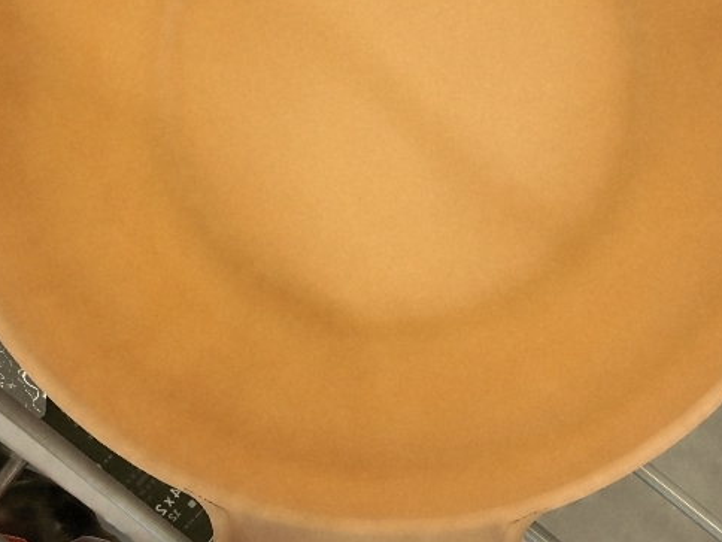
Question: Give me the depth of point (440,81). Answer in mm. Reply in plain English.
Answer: I'd say 194 mm.

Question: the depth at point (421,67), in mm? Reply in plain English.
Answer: It's about 194 mm away.

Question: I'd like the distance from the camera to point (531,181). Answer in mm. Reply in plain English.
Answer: Roughly 195 mm.

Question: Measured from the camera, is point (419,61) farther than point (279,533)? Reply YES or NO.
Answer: YES

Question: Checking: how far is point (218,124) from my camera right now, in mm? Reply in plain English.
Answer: Somewhere near 197 mm.

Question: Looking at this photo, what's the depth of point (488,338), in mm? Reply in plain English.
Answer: 194 mm or so.

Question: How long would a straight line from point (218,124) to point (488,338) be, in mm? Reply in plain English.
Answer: Roughly 56 mm.

